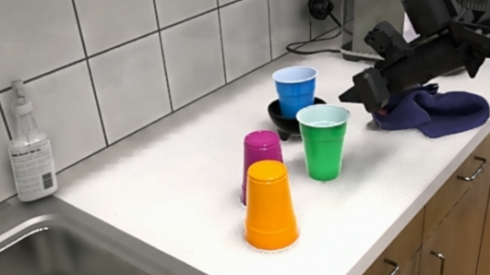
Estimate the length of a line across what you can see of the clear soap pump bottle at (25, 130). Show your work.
True size: about 22.3 cm
Endpoints: (15, 79), (39, 198)
Apparent size = sqrt((39 - 15)^2 + (198 - 79)^2) = 121 px
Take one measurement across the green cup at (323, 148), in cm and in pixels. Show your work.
True size: about 13.7 cm
Endpoints: (323, 104), (323, 180)
Apparent size = 180 - 104 = 76 px
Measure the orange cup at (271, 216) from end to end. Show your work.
True size: about 13.9 cm
Endpoints: (271, 160), (271, 252)
Apparent size = 252 - 160 = 92 px
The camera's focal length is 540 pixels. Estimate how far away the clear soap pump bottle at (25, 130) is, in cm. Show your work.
Distance from the camera = focal length * true size / apparent size = 540 * 22.3 / 121 = 99.5 cm
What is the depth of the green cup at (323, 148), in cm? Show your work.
Distance from the camera = focal length * true size / apparent size = 540 * 13.7 / 76 = 97.3 cm
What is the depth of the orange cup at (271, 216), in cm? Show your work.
Distance from the camera = focal length * true size / apparent size = 540 * 13.9 / 92 = 81.6 cm
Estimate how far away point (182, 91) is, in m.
1.33
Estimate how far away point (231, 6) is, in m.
1.38
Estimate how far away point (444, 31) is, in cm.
151.7
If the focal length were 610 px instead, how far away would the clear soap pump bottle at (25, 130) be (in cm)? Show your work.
Distance from the camera = focal length * true size / apparent size = 610 * 22.3 / 121 = 112.4 cm
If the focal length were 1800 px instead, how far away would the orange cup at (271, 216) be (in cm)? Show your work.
Distance from the camera = focal length * true size / apparent size = 1800 * 13.9 / 92 = 272.0 cm
